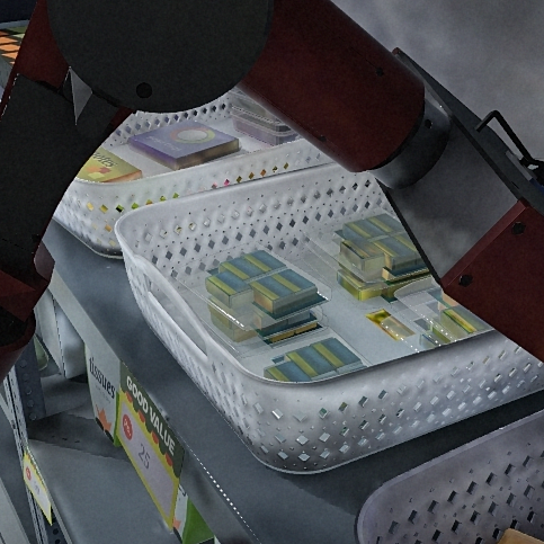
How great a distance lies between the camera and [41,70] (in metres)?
0.298

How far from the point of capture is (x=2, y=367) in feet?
1.114

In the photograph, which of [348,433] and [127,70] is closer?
[127,70]

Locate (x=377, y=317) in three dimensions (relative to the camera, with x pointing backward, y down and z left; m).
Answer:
(-0.675, 0.033, -0.076)

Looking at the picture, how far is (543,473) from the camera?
470 millimetres

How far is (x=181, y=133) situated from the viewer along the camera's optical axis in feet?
3.206

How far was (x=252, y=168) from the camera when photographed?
786 mm

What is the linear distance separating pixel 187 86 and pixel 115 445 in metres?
0.929

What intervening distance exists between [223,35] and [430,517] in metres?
0.267

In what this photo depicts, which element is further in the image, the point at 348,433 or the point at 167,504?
the point at 167,504

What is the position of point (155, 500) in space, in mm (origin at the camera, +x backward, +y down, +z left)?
(-599, 147, 75)

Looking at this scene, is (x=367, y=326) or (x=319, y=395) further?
(x=367, y=326)

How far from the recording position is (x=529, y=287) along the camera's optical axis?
34.0 centimetres

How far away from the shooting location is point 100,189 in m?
0.724

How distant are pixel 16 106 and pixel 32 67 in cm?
1.4

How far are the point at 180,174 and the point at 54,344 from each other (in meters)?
0.639

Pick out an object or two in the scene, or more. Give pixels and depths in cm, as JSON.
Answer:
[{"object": "purple note pack", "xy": [208, 143], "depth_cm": 95.0}, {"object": "eraser packet", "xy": [368, 250], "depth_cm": 69.1}, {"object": "price card", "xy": [142, 422], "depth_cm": 60.5}]

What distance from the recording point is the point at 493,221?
1.085 feet
